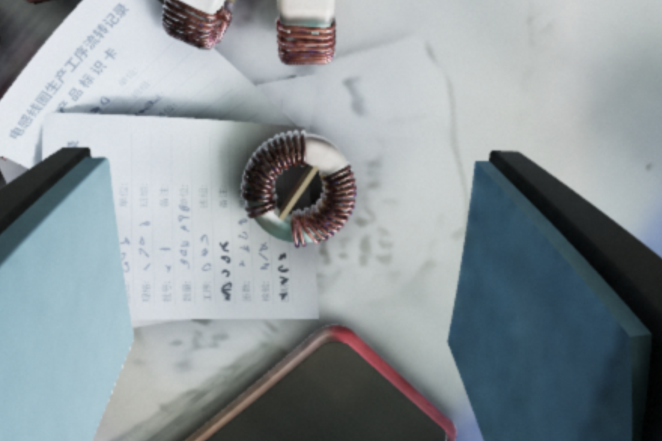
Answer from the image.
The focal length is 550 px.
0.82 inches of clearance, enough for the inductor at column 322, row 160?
no

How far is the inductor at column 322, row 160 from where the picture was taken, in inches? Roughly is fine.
7 inches

